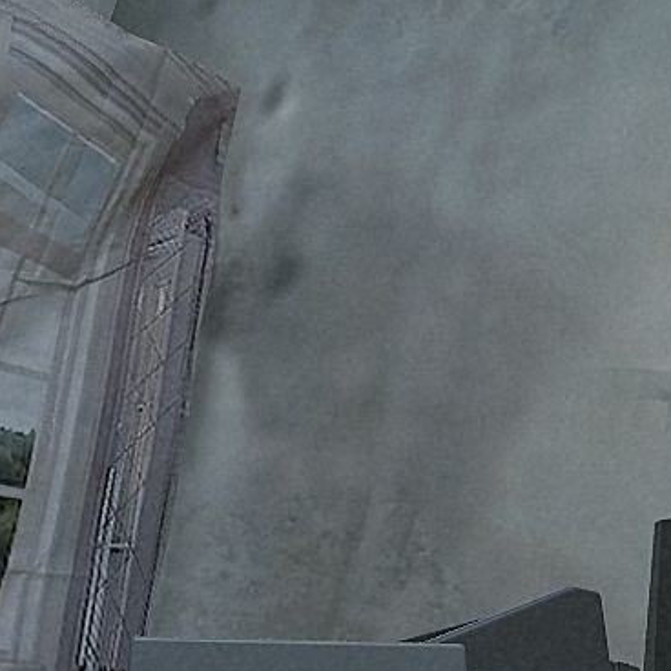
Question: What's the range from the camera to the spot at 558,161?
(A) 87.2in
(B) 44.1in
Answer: B

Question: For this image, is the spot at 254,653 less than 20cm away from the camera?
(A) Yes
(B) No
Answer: A

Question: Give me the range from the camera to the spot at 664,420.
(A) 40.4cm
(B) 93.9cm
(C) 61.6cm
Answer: B

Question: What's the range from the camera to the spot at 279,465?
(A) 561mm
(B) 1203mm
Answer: B

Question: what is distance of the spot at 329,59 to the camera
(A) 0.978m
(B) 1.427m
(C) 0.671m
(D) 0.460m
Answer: B

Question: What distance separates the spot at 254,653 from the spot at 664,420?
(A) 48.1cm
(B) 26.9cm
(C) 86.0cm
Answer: C

